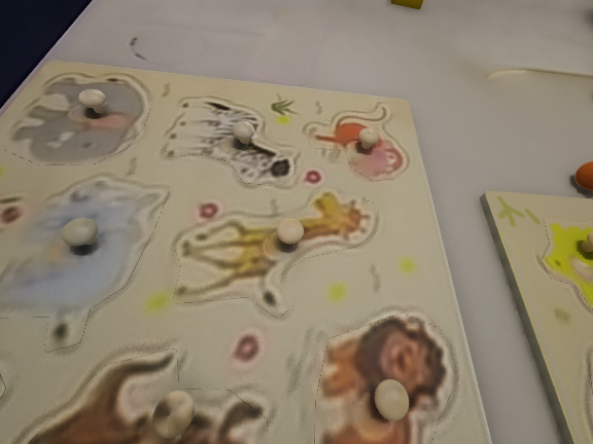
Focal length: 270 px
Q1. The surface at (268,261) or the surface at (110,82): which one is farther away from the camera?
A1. The surface at (110,82) is the more distant one.

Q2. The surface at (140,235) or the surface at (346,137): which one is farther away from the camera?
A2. The surface at (346,137) is the more distant one.

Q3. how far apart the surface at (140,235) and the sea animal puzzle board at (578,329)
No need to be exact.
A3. My estimate is 0.20 metres.

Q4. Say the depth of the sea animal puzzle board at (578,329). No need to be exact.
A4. 0.11 metres or so.

